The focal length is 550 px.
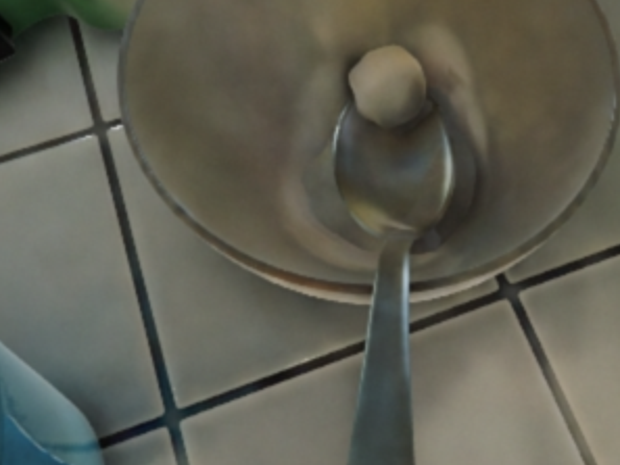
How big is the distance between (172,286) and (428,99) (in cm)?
10.6

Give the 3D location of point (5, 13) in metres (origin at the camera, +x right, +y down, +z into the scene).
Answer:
(-0.109, -0.078, 0.242)

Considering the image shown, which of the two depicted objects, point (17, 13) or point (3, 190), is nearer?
point (3, 190)

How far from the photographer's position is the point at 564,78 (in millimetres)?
152

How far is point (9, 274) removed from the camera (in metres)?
0.20

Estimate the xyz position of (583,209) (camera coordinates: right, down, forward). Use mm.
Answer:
(93, -8, 178)

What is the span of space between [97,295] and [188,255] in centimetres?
3.1

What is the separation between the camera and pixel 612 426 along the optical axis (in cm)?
14.5

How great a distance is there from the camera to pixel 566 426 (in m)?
0.15

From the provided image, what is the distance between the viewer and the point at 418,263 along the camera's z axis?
0.17 m

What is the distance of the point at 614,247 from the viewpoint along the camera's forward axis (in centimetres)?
17.1

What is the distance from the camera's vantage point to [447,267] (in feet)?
0.50

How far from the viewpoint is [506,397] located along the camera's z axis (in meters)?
0.15

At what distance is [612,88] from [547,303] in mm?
68

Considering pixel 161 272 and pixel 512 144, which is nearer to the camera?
pixel 512 144

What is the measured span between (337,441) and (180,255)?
3.22 inches

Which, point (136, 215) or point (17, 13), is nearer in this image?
point (136, 215)
